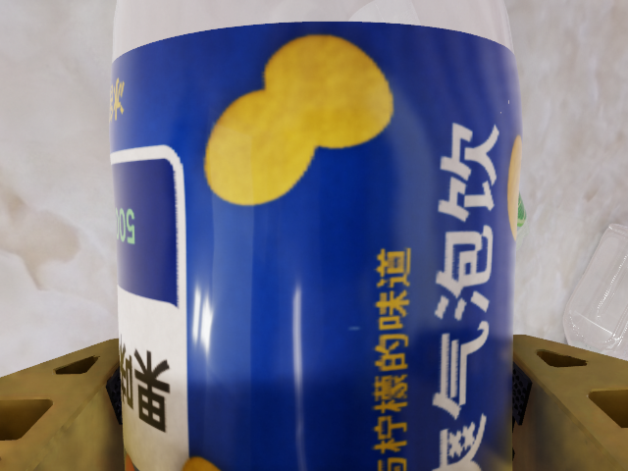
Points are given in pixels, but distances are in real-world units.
measured distance the point at column 539, row 200 to the point at column 473, row 258	38.2 cm
the point at column 482, row 85 to the point at column 13, row 442 dist	6.5 cm
nearest pick (the point at column 566, row 464, the point at column 590, row 252)	The point at column 566, row 464
